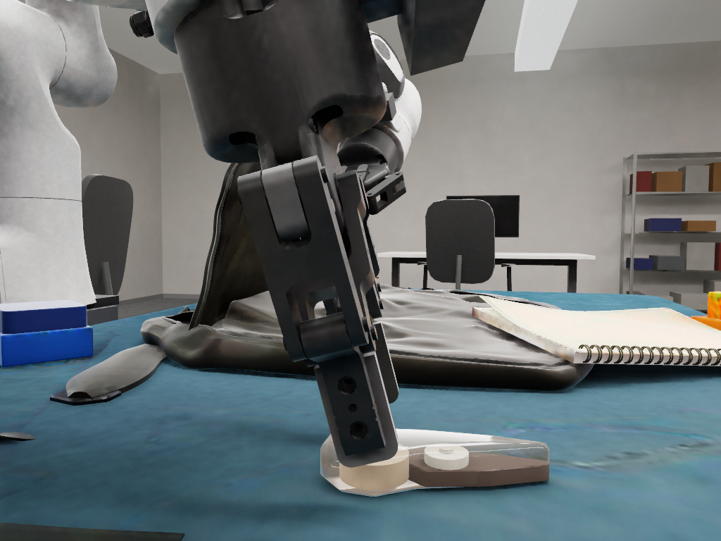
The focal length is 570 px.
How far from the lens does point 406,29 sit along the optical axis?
230mm

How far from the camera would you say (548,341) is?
0.400m

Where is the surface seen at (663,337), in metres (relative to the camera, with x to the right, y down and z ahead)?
(0.240, 0.053, 0.451)

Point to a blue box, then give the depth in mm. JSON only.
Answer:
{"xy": [36, 327], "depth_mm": 434}

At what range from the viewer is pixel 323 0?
0.196m

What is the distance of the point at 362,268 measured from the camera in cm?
19.8

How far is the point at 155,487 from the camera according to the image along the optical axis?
0.221 metres

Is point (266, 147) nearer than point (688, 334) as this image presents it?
Yes

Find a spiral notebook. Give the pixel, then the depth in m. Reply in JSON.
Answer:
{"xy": [662, 329], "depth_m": 0.486}

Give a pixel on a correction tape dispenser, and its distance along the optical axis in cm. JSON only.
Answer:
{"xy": [453, 468], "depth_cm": 21.9}

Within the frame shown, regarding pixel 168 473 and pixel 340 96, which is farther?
pixel 168 473

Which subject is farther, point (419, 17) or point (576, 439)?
point (576, 439)

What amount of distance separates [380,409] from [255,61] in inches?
4.96

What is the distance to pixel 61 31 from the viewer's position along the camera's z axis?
738 millimetres

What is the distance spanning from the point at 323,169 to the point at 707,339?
1.391ft

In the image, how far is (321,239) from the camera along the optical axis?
16.6 centimetres

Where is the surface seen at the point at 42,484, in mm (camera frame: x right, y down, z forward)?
(-124, 84, 223)

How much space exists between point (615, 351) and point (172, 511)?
298mm

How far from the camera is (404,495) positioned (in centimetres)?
21.5

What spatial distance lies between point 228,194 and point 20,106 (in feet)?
1.395
